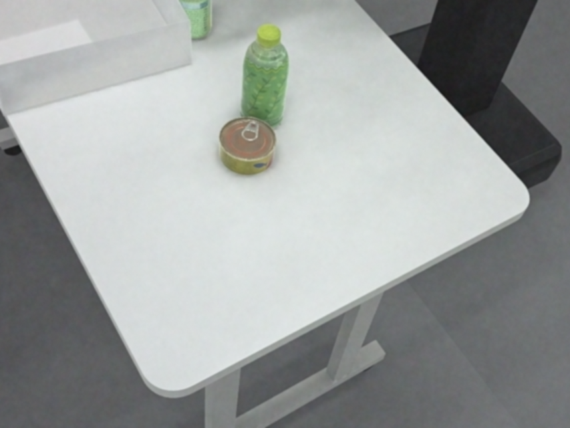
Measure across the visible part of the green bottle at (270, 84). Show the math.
Physical size ≈ 6.0 cm
Opposite edges: (241, 81), (287, 86)
Size in the image = √((287 − 241)² + (86 − 81)²) = 46 px
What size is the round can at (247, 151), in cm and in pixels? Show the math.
Physical size ≈ 8.2 cm
Opposite edges: (247, 117), (247, 175)
Size in the image = 175 − 117 = 58 px
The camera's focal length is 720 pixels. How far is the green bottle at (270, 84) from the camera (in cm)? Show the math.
Depth = focal length × physical size / size in the image = 720 × 6.0 / 46 = 93.9 cm
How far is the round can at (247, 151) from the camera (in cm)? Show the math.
Depth = focal length × physical size / size in the image = 720 × 8.2 / 58 = 101.8 cm
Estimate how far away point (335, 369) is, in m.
1.51
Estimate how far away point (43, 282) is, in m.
1.67
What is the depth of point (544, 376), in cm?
173.9
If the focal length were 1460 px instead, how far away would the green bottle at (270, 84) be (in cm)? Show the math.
Depth = focal length × physical size / size in the image = 1460 × 6.0 / 46 = 190.4 cm
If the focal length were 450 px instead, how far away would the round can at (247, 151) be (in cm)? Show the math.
Depth = focal length × physical size / size in the image = 450 × 8.2 / 58 = 63.6 cm
